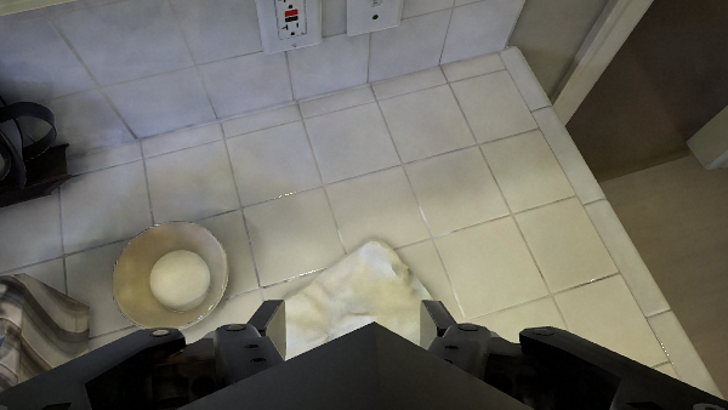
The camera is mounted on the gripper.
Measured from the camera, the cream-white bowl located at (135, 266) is 56.8 cm away.
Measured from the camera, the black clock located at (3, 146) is 55.6 cm away.
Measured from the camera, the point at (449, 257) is 62.4 cm away.
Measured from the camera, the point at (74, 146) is 65.3 cm away.
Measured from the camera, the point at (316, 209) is 64.7 cm away.
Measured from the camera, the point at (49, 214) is 63.3 cm away.
